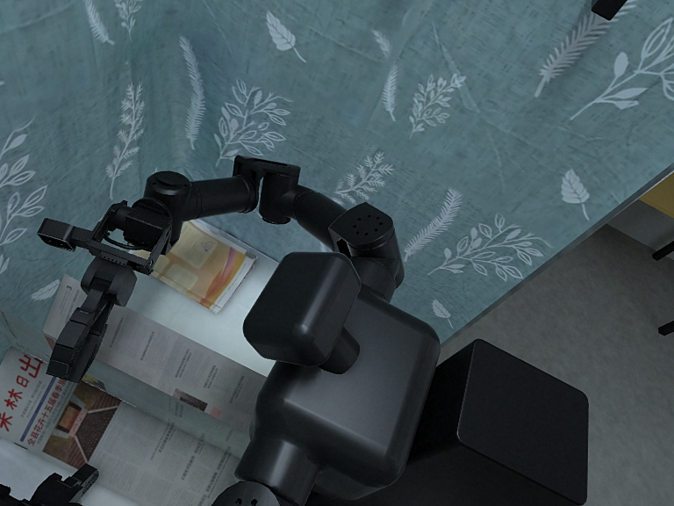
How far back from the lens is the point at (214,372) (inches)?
The point at (214,372) sits about 37.6 inches away.
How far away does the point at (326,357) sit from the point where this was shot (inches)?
21.3 inches from the camera.
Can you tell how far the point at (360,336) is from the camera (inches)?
Its depth is about 25.5 inches.
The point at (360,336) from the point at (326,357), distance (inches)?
Approximately 4.6 inches.
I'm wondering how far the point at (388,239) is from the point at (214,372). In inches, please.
About 19.0 inches, straight-line.
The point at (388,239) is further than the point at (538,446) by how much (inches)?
Around 8.0 inches, I think.
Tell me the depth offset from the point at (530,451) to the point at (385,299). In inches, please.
The point at (385,299) sits 7.4 inches further back.
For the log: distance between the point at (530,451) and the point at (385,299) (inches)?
Looks like 11.5 inches.
